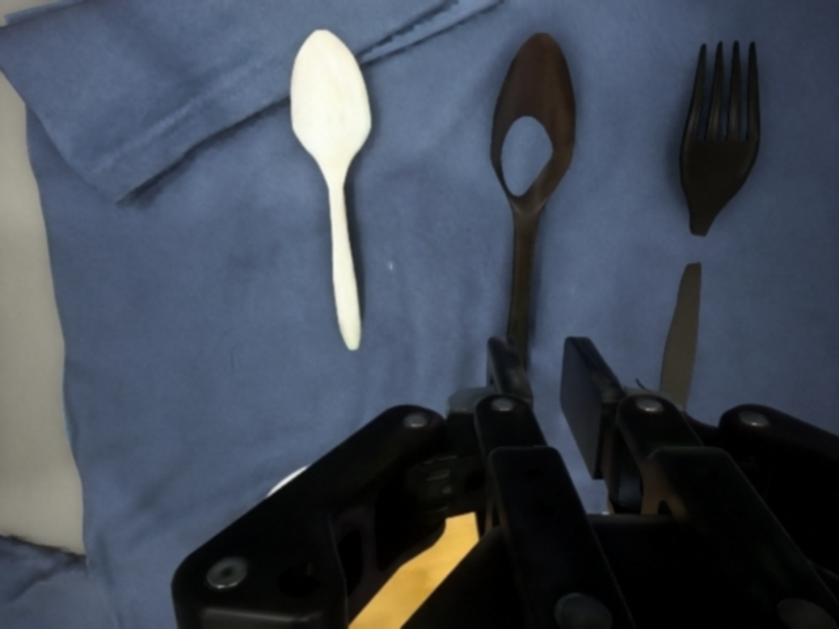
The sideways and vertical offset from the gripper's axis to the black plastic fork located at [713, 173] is 8.0 centimeters to the right and 4.3 centimeters up.
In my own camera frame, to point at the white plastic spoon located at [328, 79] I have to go up.
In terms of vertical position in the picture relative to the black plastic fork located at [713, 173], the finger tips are further down.
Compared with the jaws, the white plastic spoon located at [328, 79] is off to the left.
